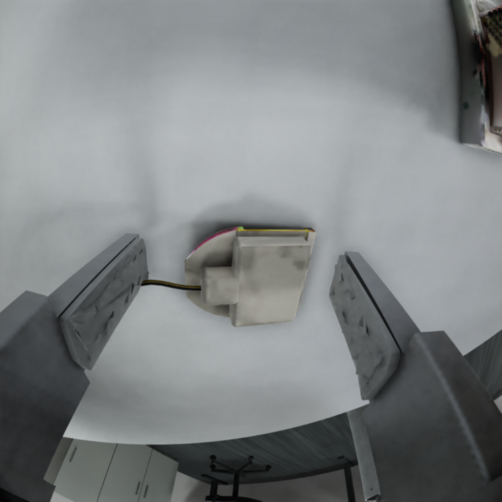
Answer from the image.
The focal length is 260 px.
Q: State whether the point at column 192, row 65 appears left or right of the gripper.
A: left
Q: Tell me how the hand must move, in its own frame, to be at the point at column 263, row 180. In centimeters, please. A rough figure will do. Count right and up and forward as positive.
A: 1, 2, 2
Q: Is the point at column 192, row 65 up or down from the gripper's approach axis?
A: up
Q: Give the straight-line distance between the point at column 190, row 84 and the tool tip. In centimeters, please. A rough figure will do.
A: 6
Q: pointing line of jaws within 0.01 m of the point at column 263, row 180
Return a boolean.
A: False
